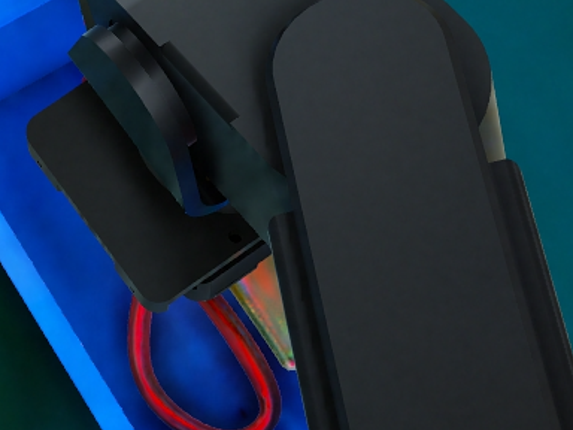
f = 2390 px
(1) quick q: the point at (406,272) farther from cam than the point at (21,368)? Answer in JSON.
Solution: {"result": false}
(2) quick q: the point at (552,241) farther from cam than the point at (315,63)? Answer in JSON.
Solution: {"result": true}
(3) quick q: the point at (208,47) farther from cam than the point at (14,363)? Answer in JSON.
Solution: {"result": false}
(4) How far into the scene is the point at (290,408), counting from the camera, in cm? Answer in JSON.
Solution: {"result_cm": 84}
